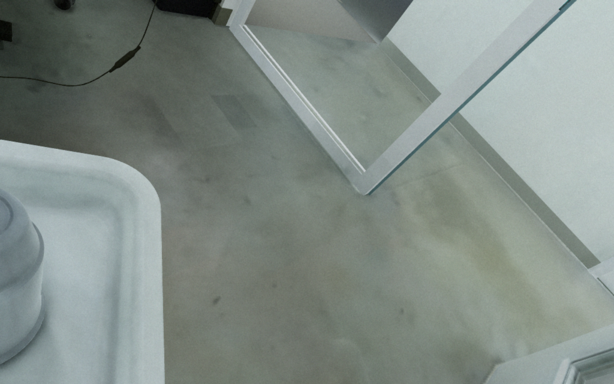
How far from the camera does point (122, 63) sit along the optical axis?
2.586 ft

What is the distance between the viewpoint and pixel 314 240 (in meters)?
1.36

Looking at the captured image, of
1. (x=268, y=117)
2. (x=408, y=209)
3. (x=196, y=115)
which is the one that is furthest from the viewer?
(x=408, y=209)

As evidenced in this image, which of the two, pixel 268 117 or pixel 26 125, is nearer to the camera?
pixel 26 125

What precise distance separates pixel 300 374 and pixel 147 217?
95.6 centimetres

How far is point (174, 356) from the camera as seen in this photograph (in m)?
0.87

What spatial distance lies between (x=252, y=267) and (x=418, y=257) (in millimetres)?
836

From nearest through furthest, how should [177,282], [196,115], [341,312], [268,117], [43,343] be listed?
[43,343], [177,282], [341,312], [196,115], [268,117]

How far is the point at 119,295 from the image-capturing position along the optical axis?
17.9 centimetres

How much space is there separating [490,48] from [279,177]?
2.833 ft

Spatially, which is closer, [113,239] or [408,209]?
[113,239]

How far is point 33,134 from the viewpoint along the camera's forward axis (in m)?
1.02

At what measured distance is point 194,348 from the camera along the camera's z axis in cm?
90.9

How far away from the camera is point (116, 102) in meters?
1.25

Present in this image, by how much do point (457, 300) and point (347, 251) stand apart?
1.918 feet

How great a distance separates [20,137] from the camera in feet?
3.27

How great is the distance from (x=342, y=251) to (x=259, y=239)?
34.9cm

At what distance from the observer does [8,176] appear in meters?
0.18

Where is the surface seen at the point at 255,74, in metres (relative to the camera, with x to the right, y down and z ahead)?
(-0.256, -0.578, 1.851)

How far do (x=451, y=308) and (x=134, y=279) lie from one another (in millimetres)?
1603

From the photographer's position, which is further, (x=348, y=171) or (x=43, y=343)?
(x=348, y=171)

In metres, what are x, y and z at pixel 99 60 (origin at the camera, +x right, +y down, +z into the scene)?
(-0.736, -0.466, 1.329)

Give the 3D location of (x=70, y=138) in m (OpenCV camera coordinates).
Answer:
(-0.677, -0.152, 1.075)
